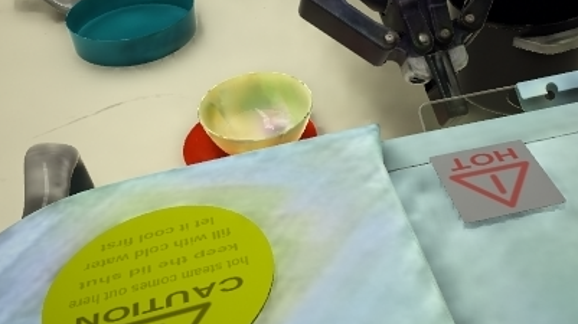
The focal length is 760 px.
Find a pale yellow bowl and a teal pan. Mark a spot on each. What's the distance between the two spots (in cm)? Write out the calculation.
Pale yellow bowl: at (251, 97), depth: about 57.6 cm
Teal pan: at (162, 18), depth: about 71.9 cm
Offset across the image: about 12.6 cm
Depth offset = 71.9 - 57.6 = 14.3 cm
Total distance = sqrt(offset across the image^2 + depth offset^2) = sqrt(12.6^2 + 14.3^2) = 19.1 cm
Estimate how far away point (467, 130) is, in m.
0.245
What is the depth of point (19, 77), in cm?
65.1
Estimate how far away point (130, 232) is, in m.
0.204
